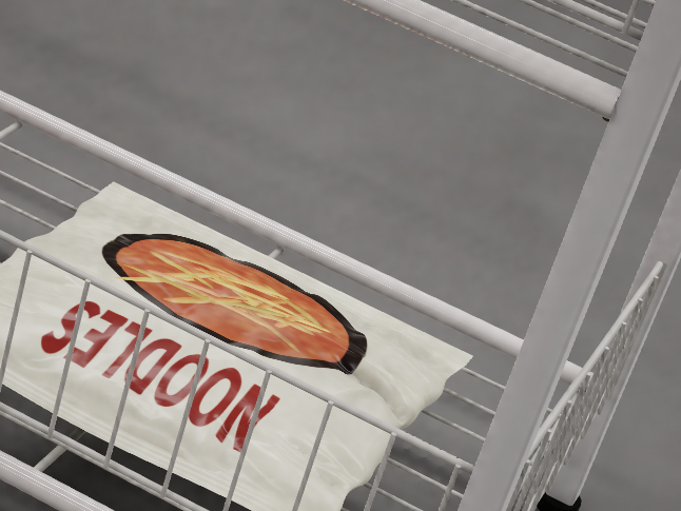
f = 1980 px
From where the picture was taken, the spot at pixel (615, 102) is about 0.63 m away.
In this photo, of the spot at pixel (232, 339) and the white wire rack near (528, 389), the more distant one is the spot at pixel (232, 339).
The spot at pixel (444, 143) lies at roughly 1.32 m from the camera.
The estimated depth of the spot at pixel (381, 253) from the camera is 1.17 m.
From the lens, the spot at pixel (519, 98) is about 1.41 m away.
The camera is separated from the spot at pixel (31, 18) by 1.31 m.
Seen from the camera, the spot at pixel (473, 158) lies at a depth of 1.31 m.
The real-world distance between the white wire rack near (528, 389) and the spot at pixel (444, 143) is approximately 0.65 m.
